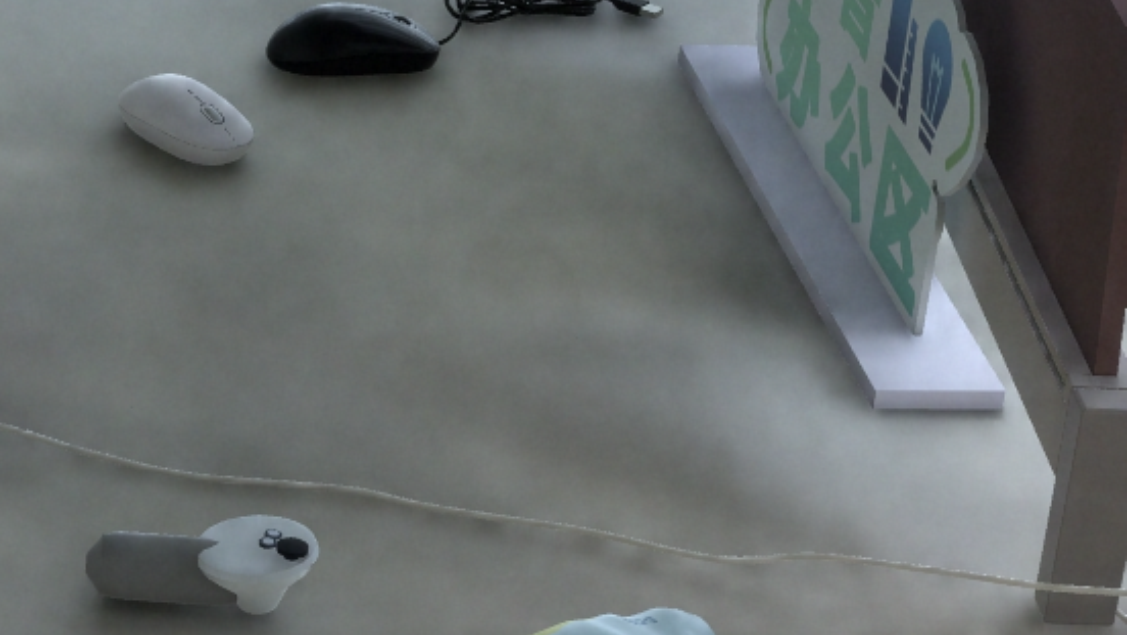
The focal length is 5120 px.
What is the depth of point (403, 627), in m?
2.696
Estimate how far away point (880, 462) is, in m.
2.924
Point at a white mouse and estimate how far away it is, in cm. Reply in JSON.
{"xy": [199, 109], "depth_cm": 318.6}
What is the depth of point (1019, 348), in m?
2.853
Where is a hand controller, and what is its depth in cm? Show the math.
Location: (205, 566)
Endpoints: (89, 547), (309, 569)
Apparent span = √((309 − 89)² + (569 − 547)²) = 221 px
Actual span ≈ 11.7 cm
Depth = focal length × actual span ÷ apparent span = 5120 × 11.7 ÷ 221 = 271.1 cm
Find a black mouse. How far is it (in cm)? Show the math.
Location: (405, 39)
Endpoints: (267, 43), (432, 35)
Apparent span = √((432 − 267)² + (43 − 35)²) = 165 px
Actual span ≈ 11.0 cm
Depth = focal length × actual span ÷ apparent span = 5120 × 11.0 ÷ 165 = 341.3 cm
